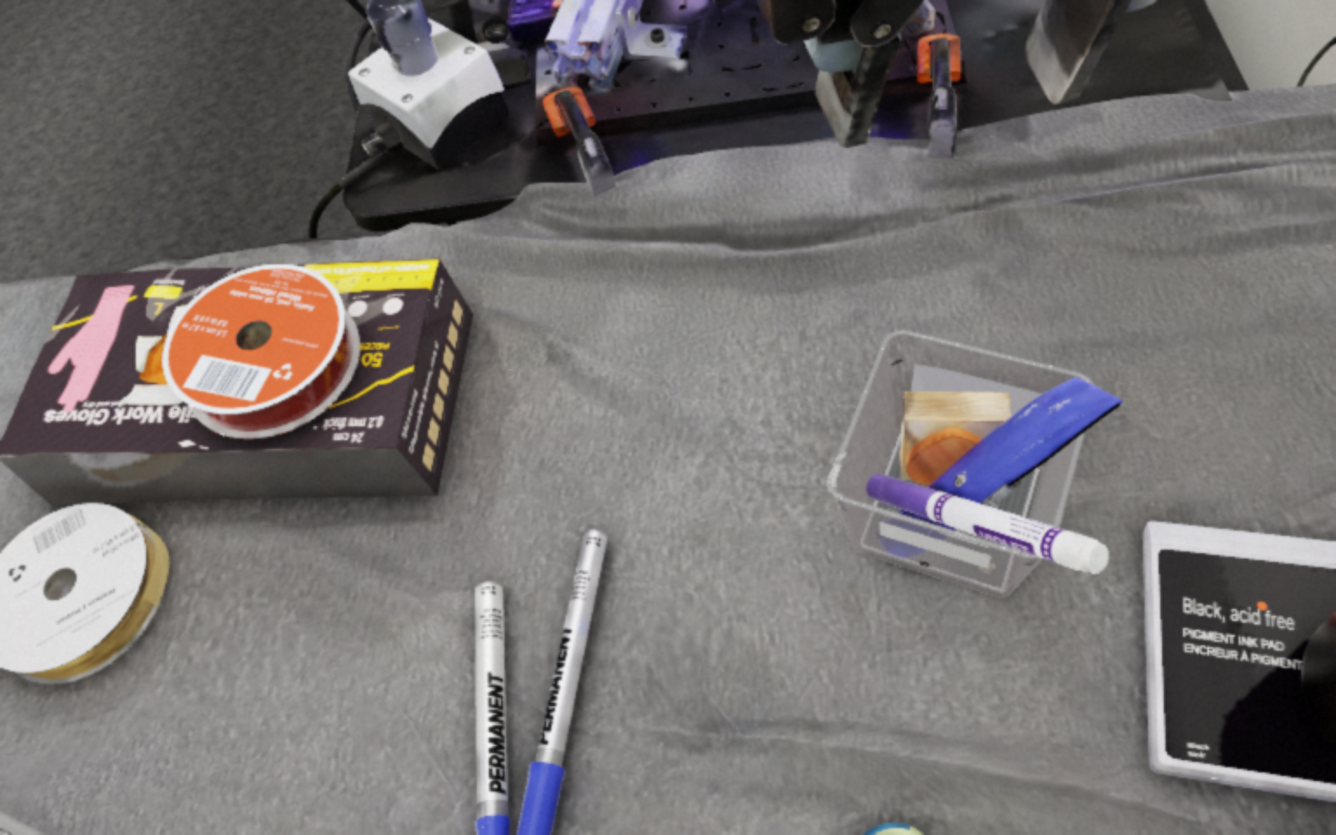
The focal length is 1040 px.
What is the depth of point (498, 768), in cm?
49.3
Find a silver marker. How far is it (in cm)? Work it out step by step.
Location: (489, 734)
Edge pixels: (490, 581), (492, 815)
Size in pixels = sqrt((492 - 490)**2 + (815 - 581)**2) = 234 px
True size ~ 11.7 cm
Depth = focal length * true size / size in pixels = 1040 * 11.7 / 234 = 52.0 cm
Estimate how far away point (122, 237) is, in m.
1.82
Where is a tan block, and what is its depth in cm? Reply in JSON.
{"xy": [922, 456], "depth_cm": 52.1}
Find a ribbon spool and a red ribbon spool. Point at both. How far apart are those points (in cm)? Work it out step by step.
Ribbon spool: pixel (80, 571), depth ~ 57.6 cm
Red ribbon spool: pixel (232, 340), depth ~ 56.2 cm
Offset across the image ~ 15.6 cm
Depth offset = 57.6 - 56.2 = 1.4 cm
Total distance = sqrt(offset across the image**2 + depth offset**2) = sqrt(15.6**2 + 1.4**2) = 15.7 cm
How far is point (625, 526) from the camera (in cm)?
56.5
